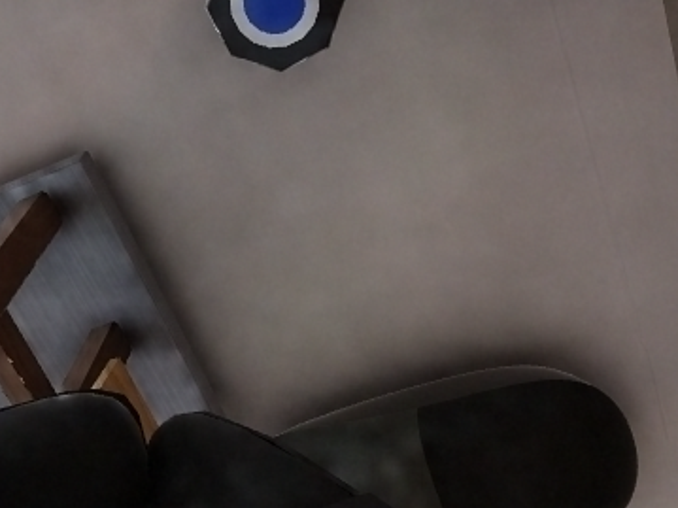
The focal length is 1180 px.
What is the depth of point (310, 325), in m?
0.366
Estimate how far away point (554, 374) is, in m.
0.342
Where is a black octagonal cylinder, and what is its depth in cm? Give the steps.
Location: (301, 14)
Edges: (206, 6), (343, 6)
Size in the image = 343 - 206 = 137 px
True size: about 3.1 cm
Distance = focal length * true size / size in the image = 1180 * 3.1 / 137 = 26.7 cm
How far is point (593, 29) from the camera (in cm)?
30.4
